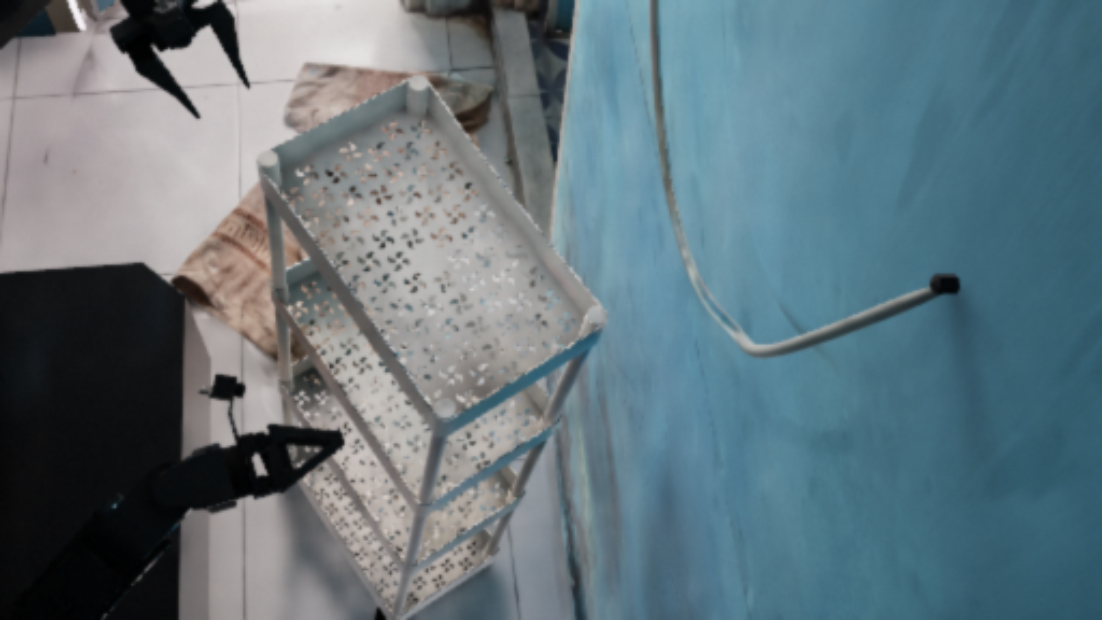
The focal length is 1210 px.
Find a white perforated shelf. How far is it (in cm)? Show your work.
Position in the image: (549, 265)
Opposite edges: (344, 307), (509, 191)
Apparent size = √((509 − 344)² + (307 − 191)²) = 202 px
Real size ≈ 19.5 cm
Distance = focal length × real size ÷ apparent size = 1210 × 19.5 ÷ 202 = 116.8 cm
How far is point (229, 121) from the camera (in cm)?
219.8
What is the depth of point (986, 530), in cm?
46.8
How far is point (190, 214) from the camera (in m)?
2.100
